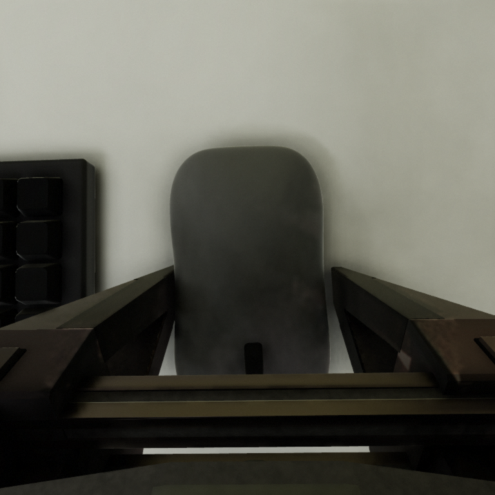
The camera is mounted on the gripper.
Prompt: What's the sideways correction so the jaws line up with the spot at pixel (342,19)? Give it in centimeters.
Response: 4.4 centimeters right

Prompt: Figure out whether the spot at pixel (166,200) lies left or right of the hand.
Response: left

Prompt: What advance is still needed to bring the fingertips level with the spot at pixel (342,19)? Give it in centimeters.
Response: 7.7 centimeters

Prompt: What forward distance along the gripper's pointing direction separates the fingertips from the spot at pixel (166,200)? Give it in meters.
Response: 0.027 meters

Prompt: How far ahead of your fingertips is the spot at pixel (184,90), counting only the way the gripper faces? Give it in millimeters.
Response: 57 millimeters

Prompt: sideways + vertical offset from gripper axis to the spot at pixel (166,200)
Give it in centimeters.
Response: 4.1 centimeters left, 2.3 centimeters up

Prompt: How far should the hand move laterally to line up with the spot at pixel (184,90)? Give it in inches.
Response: 1.3 inches left

